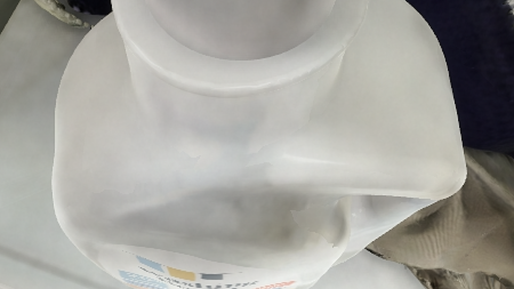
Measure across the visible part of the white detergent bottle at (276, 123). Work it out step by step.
Actual size ≈ 14.0 cm
Endpoints: (55, 116), (458, 129)
Size in the image = √((458 - 55)² + (129 - 116)²) = 403 px
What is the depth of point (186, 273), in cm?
22.1
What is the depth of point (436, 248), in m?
0.34
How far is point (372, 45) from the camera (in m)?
0.15
